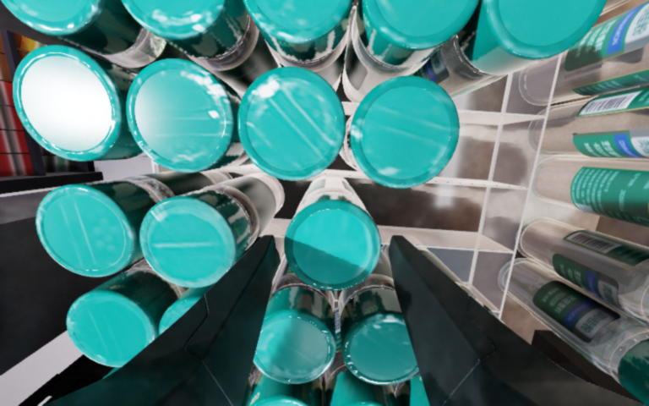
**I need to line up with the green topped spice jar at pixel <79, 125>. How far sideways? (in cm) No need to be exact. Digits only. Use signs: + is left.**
+10

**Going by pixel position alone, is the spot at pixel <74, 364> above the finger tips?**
no

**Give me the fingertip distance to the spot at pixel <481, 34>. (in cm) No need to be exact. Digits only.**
10

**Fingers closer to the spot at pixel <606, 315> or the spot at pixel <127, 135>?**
spot at pixel <127, 135>

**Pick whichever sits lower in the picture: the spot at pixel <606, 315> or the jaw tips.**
the spot at pixel <606, 315>

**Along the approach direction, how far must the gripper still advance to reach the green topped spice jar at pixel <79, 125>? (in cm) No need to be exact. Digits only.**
2

